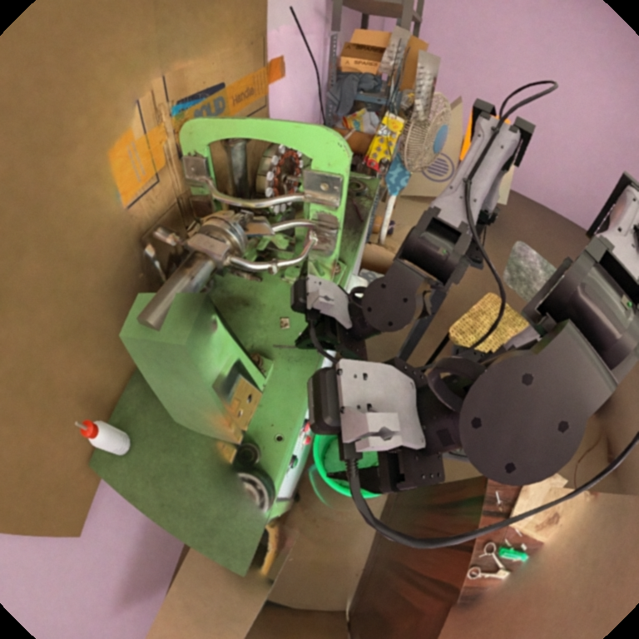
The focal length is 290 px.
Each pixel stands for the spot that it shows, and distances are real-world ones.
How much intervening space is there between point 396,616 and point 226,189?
43.64 inches

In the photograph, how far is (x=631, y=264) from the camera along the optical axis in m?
0.122

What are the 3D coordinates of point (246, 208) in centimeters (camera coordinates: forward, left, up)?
(62.5, 16.6, 25.3)

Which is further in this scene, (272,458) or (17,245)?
(272,458)

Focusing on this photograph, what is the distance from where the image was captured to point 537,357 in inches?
3.65

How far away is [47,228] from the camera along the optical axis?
0.223 meters

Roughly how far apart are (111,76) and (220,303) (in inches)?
16.93

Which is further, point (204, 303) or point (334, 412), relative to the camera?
point (204, 303)

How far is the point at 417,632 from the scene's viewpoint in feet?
1.089

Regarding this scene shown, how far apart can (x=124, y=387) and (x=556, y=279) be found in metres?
0.589

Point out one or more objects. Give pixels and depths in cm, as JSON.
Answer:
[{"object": "white glue bottle", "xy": [112, 440], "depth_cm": 32.4}, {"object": "green machine", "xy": [205, 362], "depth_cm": 29.9}, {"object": "white electric fan", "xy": [441, 134], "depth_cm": 100.0}, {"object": "green plastic bucket", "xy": [317, 440], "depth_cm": 74.8}]

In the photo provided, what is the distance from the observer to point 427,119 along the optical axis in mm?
877

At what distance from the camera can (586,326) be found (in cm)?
12.7

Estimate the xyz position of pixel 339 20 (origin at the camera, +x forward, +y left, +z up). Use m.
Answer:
(0.684, -0.075, 1.107)

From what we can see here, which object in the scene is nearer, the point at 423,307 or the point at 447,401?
the point at 447,401

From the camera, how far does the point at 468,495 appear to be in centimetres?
48.7

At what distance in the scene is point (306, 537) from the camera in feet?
2.924

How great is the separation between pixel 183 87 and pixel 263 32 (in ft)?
1.032
